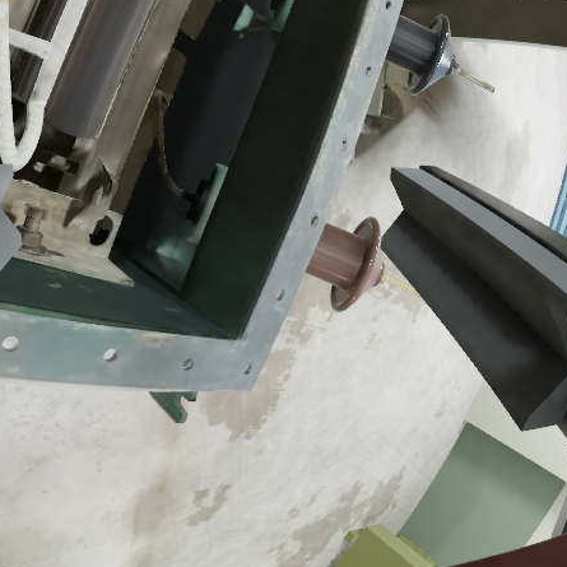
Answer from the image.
[request] checking depth order, the surface at (77, 343) or the surface at (27, 15) nearer the camera?
[reply] Comparing the surface at (77, 343) with the surface at (27, 15), the nearer to the camera is the surface at (77, 343).
[request] please estimate depth for the surface at (252, 334)
Measure in mm.
[reply] The distance between the lens and the surface at (252, 334) is 372 mm.
[request] How far is the bent white tube at (7, 134) away from the surface at (426, 83)? Measure in mm.
[reply] A string stretched from the bent white tube at (7, 134) to the surface at (426, 83) would measure 470 mm.
